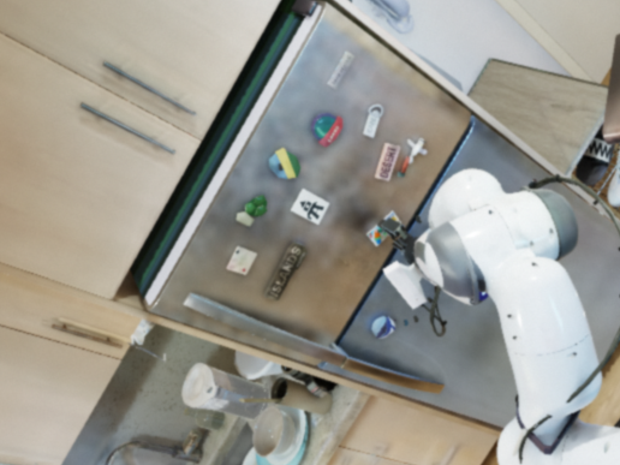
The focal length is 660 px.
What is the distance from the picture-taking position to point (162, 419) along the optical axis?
98.22 inches

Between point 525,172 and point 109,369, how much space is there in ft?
4.355

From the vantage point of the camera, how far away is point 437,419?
2.277 m

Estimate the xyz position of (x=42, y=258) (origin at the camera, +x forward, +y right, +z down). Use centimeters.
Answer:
(138.8, -54.3, 5.4)

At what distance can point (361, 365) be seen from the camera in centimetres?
168.4

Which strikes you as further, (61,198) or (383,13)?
(383,13)

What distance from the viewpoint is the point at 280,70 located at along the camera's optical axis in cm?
139.6

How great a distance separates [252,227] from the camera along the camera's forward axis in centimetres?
146.8

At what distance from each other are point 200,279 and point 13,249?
14.60 inches

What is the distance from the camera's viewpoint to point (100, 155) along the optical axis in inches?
53.61

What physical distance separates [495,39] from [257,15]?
143.6 centimetres

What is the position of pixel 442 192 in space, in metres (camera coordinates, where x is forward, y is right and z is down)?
(1.001, 0.202, -0.060)

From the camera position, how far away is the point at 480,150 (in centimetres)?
165.6

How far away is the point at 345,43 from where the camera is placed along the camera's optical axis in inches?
54.80

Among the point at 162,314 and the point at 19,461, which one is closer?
the point at 162,314

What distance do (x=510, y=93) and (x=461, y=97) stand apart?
763 mm

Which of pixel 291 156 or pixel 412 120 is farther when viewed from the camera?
pixel 412 120
